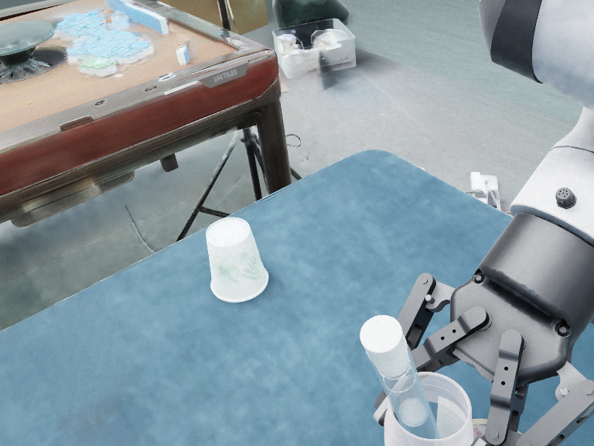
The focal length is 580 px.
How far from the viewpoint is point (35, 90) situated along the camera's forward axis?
1.333 meters

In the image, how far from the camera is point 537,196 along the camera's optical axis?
1.187ft

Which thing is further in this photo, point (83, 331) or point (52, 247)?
point (52, 247)

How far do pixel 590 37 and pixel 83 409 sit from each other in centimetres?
57.0

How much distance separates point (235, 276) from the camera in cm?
69.4

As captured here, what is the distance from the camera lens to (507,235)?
1.226 feet

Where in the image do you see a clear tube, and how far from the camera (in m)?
(420, 425), 0.337 m

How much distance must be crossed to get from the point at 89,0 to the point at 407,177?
1.493 meters

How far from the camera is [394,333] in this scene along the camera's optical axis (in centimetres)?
27.6

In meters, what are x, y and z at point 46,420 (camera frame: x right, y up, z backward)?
(-0.262, -0.206, -0.603)

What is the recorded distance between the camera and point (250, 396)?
0.600 metres

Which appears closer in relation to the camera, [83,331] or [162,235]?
[83,331]

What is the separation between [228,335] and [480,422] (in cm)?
29.8

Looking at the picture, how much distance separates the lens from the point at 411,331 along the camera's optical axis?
42.2 cm

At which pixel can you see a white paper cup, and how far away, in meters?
(239, 276), 0.696 meters

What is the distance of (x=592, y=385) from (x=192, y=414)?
39.3 centimetres

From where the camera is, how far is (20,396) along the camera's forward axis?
24.83 inches

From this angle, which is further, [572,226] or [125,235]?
[125,235]

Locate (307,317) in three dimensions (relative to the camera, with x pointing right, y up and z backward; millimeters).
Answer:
(12, -111, -681)
